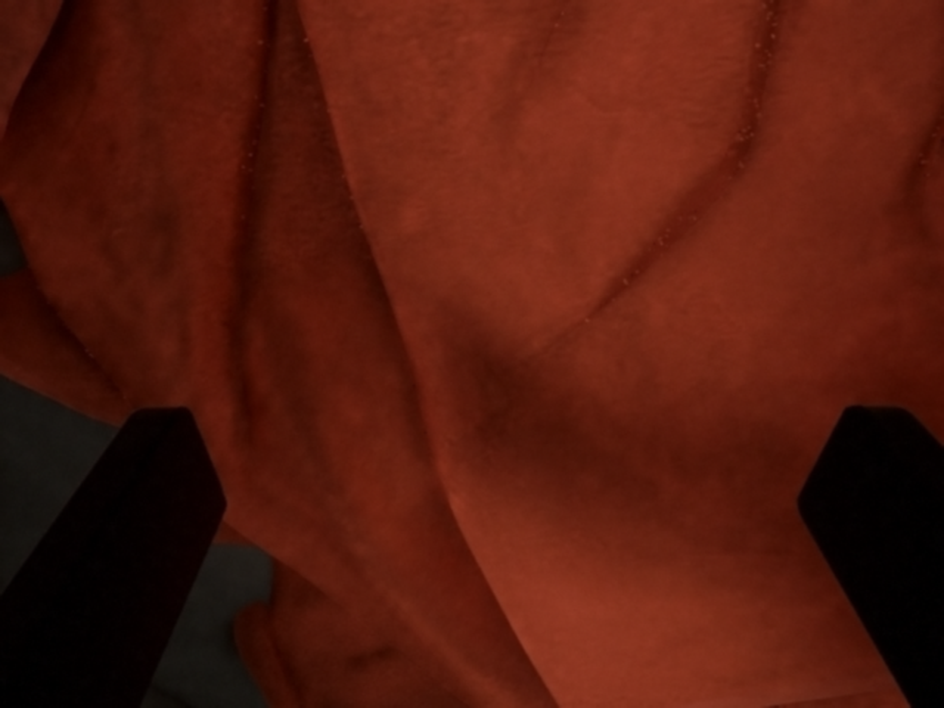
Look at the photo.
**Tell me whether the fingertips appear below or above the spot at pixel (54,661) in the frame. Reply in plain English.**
In the frame, the fingertips are above the spot at pixel (54,661).

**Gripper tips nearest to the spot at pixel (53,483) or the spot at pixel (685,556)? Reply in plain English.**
The spot at pixel (685,556) is the nearer one.

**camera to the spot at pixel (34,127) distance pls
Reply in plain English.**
11.7 centimetres or so.

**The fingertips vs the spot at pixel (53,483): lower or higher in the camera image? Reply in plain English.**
In the camera image, the fingertips appear higher than the spot at pixel (53,483).

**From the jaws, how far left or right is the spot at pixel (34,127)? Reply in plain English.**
Maybe 9.8 centimetres to the left.

